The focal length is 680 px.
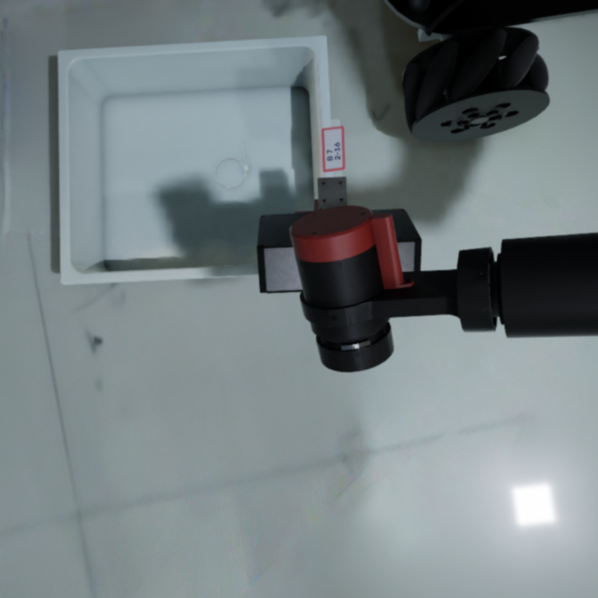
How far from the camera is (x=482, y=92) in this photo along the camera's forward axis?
654mm

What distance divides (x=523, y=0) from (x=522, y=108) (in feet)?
0.34

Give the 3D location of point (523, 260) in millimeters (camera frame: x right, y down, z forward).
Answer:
(126, -22, 383)

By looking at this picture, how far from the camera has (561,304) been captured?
14.73 inches

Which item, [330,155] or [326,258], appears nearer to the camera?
[326,258]

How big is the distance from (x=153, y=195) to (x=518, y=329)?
528mm

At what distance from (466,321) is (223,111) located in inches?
20.03

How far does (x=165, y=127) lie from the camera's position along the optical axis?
812 millimetres

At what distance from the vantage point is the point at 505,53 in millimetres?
714

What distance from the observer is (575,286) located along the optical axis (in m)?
0.37

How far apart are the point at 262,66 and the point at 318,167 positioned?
13.2 cm

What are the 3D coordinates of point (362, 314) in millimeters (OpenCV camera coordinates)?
(39, 10, 422)

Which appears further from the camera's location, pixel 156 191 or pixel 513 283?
pixel 156 191

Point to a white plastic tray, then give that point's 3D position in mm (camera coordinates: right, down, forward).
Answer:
(113, 212), at (-219, -102, 804)

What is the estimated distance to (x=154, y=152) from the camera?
810mm

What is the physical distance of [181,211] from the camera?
2.632 feet

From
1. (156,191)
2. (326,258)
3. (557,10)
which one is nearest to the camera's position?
(326,258)

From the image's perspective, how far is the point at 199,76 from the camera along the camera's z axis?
783mm
